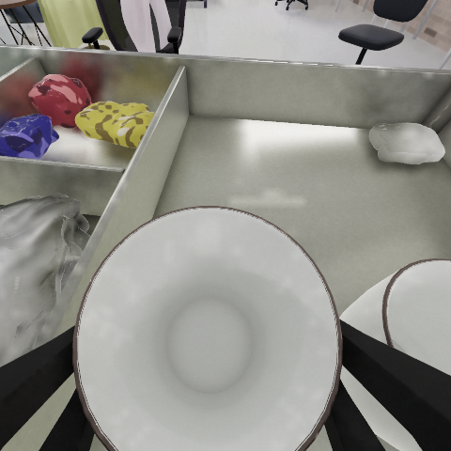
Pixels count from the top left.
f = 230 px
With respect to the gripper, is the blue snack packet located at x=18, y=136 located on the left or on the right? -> Left
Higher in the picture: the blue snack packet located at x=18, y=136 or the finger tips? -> The blue snack packet located at x=18, y=136
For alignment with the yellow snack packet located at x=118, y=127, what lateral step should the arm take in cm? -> 10.1 centimetres to the left
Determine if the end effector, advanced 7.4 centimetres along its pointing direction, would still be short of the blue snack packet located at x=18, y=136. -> Yes
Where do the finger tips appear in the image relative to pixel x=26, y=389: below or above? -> Above
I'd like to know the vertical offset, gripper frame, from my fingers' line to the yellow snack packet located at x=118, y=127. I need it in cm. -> 7.5 centimetres up
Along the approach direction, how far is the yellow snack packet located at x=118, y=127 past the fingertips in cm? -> 20.8 centimetres
